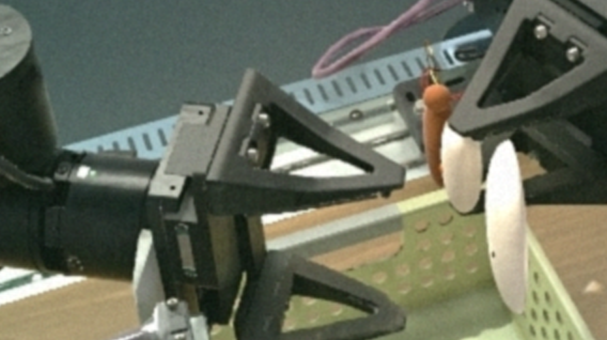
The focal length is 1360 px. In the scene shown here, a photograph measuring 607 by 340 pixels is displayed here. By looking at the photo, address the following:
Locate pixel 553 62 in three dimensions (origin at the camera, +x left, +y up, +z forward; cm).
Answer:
(-11.4, 4.9, 61.5)

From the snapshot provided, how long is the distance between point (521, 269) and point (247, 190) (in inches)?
4.57

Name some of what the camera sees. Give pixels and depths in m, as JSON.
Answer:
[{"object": "white ornament", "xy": [502, 235], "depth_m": 0.552}]

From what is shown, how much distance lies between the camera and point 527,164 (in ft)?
3.04

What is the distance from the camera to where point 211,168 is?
546 millimetres

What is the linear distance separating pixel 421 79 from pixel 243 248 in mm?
350

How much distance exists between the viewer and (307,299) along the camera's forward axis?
86.3cm

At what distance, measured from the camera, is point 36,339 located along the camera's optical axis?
0.86 m

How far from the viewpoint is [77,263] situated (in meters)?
0.61

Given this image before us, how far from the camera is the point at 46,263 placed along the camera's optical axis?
61.9cm

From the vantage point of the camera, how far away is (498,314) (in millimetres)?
834

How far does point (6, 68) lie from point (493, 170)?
0.20 meters

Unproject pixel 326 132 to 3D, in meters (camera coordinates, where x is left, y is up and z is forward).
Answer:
(-0.010, 0.016, 0.578)

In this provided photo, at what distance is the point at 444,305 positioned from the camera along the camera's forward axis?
33.20 inches
